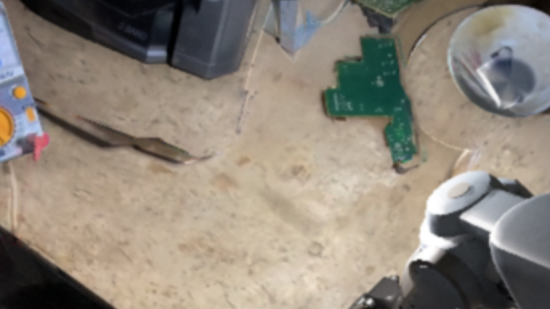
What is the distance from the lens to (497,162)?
1970 millimetres

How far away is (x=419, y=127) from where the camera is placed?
1.99 m

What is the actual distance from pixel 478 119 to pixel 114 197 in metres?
0.34

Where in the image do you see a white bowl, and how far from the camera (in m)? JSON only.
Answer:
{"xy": [497, 55], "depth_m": 2.011}

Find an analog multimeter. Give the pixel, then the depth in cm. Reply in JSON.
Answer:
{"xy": [4, 120], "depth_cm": 197.4}

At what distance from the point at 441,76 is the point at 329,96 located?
11.1cm

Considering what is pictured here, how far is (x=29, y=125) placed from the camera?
6.496 ft

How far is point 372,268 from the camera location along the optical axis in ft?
6.34

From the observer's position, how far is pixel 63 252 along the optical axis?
1960 mm

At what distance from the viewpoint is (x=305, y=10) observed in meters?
2.06

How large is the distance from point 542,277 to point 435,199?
6.53 inches

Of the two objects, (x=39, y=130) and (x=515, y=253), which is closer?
(x=515, y=253)

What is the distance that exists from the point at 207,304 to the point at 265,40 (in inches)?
10.77

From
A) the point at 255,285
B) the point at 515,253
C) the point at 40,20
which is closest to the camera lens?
the point at 515,253

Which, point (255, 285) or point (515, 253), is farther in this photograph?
point (255, 285)

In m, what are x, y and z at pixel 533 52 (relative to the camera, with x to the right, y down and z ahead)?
(0.239, -0.095, 2.005)

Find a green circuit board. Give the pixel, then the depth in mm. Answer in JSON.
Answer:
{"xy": [361, 92], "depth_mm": 1991}

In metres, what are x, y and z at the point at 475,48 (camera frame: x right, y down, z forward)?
(0.185, -0.098, 2.004)

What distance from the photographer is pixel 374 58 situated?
6.603 ft

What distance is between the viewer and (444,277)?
61.53 inches
